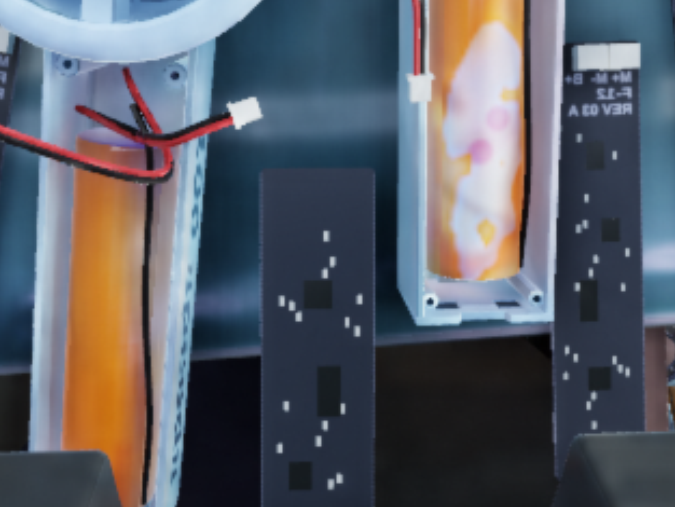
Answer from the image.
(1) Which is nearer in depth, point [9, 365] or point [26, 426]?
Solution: point [9, 365]
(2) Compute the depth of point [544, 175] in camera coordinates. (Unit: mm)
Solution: roughly 159mm
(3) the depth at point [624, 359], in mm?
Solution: roughly 189mm
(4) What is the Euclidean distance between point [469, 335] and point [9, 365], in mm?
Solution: roughly 99mm
